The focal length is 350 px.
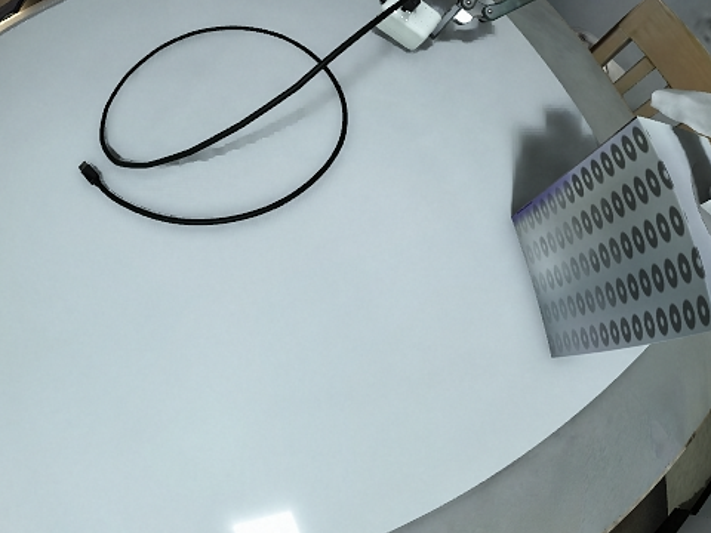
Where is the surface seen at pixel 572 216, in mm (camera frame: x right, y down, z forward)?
(127, -29, 176)

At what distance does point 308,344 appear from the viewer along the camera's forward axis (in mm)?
189

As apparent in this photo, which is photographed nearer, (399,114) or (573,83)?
(399,114)

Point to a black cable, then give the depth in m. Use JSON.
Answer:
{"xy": [86, 172], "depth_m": 0.186}

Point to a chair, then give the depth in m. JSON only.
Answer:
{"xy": [682, 73], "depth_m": 0.308}

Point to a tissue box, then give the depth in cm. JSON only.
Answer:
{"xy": [655, 271], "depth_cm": 12.4}

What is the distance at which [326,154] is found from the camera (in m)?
0.225

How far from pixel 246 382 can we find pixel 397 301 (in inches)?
3.88

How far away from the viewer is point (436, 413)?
188 mm

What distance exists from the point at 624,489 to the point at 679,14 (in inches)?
54.79

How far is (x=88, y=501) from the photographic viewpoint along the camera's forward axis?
13.4cm

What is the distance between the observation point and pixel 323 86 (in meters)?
0.242

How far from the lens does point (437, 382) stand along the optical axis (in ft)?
0.636

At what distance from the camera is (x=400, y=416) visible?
0.185 meters

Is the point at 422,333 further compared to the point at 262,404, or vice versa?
the point at 422,333

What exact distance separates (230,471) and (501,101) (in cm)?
34.9

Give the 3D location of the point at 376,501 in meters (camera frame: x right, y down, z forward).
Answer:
(0.010, 0.134, 0.168)

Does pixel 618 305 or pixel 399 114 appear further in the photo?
pixel 399 114

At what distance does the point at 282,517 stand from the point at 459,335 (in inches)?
5.98

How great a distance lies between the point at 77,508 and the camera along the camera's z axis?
5.14 inches
